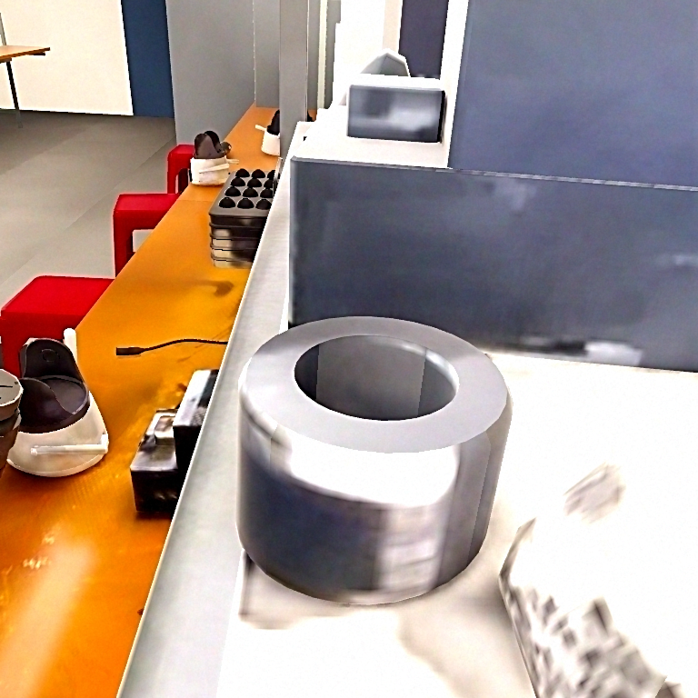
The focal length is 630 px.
Question: distance camera the spot at pixel (50,581)
Measure in m.
Answer: 0.675 m

Question: Distance between the spot at pixel (540,384) and the spot at pixel (50,581) please
Measure in m.
Answer: 0.634 m

Question: Give me the depth of the spot at pixel (314,469). Measure in m.
Answer: 0.128 m

Question: Of the spot at pixel (576,236) and the spot at pixel (240,372), which lies nearer to the camera?
Answer: the spot at pixel (576,236)

Question: What's the length of the vector from the spot at pixel (314,469) to the spot at pixel (576,236)? Measure in m.
Answer: 0.145 m

Question: Taking depth into account, what's the distance between the spot at pixel (240,372) and the spot at pixel (426,252)? Measure in m.
Answer: 0.091 m

